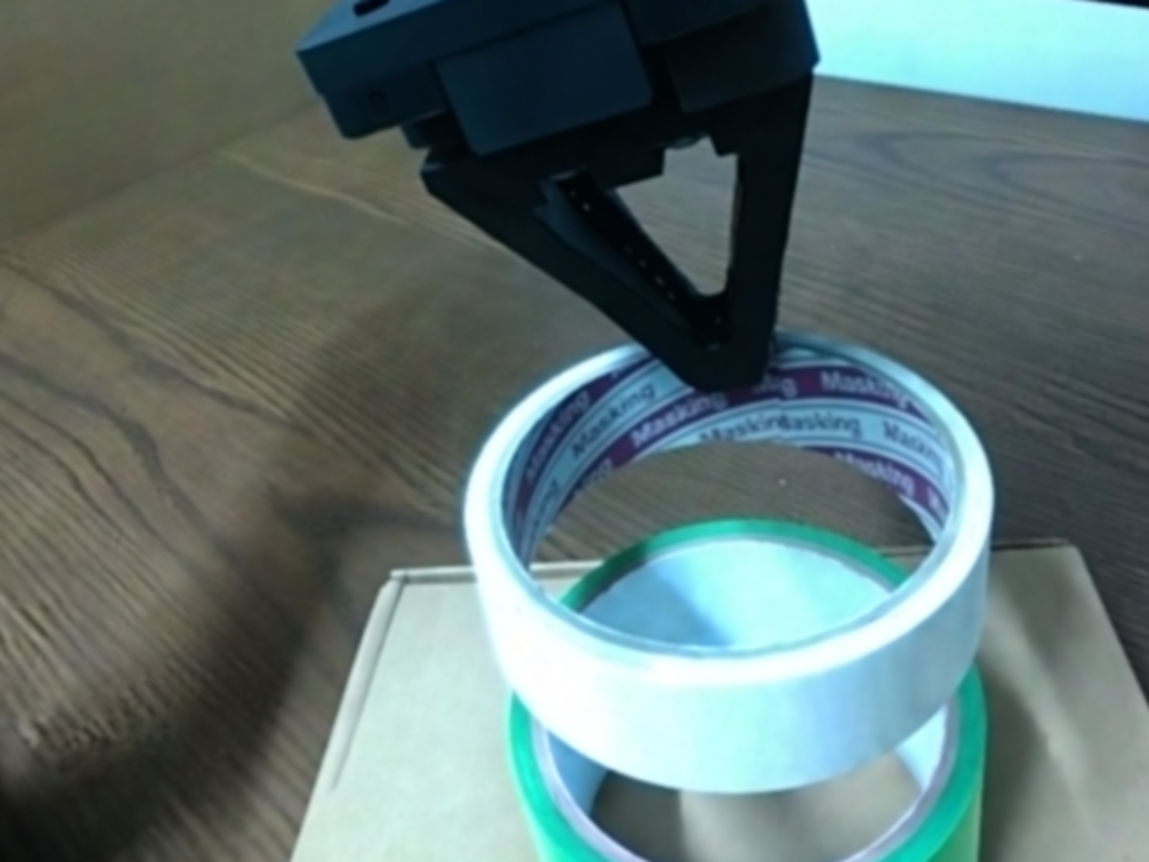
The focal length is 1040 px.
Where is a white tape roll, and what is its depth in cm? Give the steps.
Pixel: (665, 697)
Edges: (480, 587), (989, 541)
Apparent span = √((989 - 480)² + (587 - 541)²) = 511 px
Actual span ≈ 7.9 cm
Distance = focal length × actual span / apparent span = 1040 × 7.9 / 511 = 16.1 cm
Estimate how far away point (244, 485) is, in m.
0.516
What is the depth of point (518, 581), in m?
0.165
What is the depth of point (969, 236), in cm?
62.2
